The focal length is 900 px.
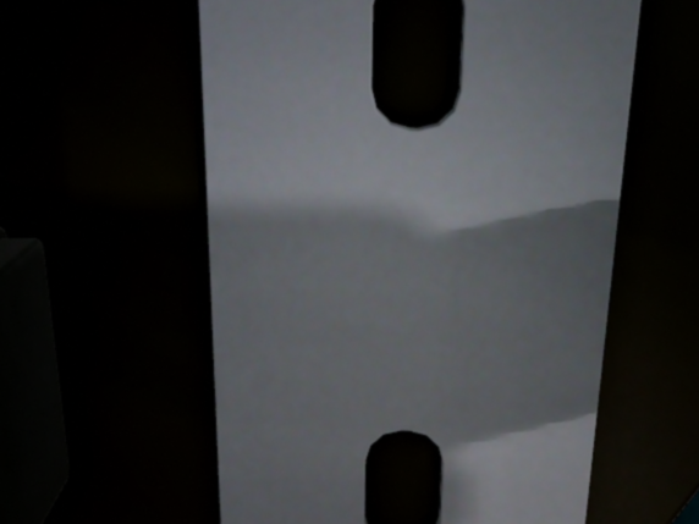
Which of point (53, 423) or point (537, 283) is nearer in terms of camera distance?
point (53, 423)

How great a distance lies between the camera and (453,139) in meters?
0.09

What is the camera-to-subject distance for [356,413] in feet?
0.33

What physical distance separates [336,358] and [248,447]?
0.049 feet

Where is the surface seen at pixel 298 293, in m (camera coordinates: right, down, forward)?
(-0.005, 0.003, 0.096)

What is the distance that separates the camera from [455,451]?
4.01 inches

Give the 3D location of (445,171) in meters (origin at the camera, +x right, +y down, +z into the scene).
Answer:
(0.010, -0.009, 0.092)

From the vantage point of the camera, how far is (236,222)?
0.09 meters

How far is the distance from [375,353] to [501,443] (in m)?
0.02

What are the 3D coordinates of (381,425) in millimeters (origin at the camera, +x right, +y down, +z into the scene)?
(4, 18, 101)

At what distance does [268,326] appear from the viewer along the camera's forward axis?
98 mm

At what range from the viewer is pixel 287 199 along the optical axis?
0.09 metres

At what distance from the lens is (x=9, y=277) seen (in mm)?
66

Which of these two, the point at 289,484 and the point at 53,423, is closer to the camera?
the point at 53,423

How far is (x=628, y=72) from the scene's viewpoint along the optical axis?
0.09m

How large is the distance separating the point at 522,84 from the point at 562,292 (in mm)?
22

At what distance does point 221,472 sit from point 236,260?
2.6cm

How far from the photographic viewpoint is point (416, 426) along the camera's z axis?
0.331ft

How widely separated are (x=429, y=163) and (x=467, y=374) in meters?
0.02

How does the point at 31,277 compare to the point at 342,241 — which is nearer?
the point at 31,277

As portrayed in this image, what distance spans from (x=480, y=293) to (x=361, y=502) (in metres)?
0.03
